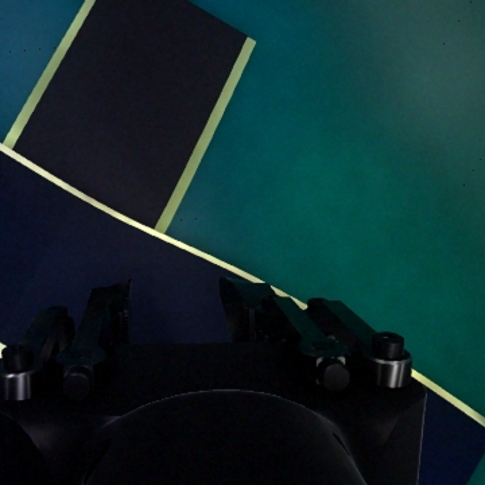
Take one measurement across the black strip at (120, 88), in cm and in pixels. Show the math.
Real size ~ 8.7 cm
Opposite edges: (55, 52), (211, 139)
Size in the image = sqrt((211 - 55)**2 + (139 - 52)**2) = 179 px
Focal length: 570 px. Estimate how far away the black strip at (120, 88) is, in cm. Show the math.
Depth = focal length * real size / size in the image = 570 * 8.7 / 179 = 27.7 cm
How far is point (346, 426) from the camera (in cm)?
10.6
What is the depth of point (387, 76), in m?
0.28
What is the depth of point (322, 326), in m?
0.15
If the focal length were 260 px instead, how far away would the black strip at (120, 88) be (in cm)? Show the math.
Depth = focal length * real size / size in the image = 260 * 8.7 / 179 = 12.6 cm
